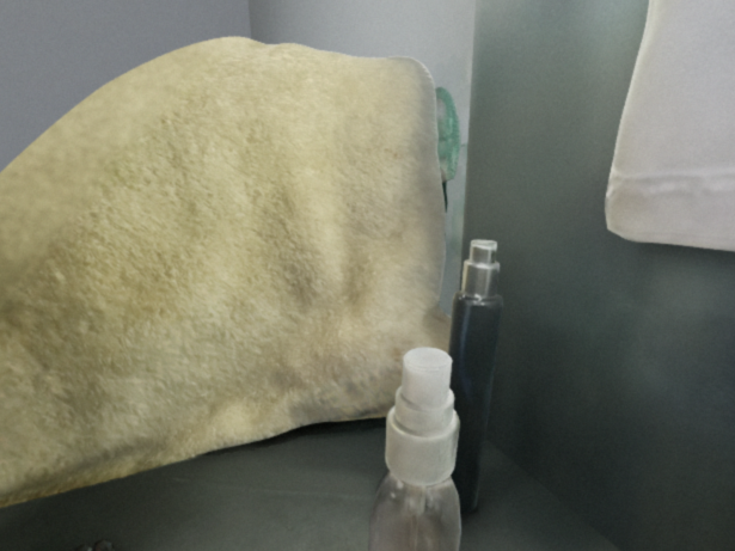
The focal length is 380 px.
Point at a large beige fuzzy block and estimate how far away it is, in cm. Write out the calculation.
Position in the image: (65, 299)
Endpoints: (122, 74), (211, 450)
Size in pixels = √((211 - 122)² + (450 - 74)²) = 386 px
True size ≈ 25.3 cm
Depth = focal length · true size / size in pixels = 380 · 25.3 / 386 = 24.9 cm
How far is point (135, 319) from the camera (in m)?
0.249
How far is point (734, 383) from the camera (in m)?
0.145
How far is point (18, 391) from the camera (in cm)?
23.3
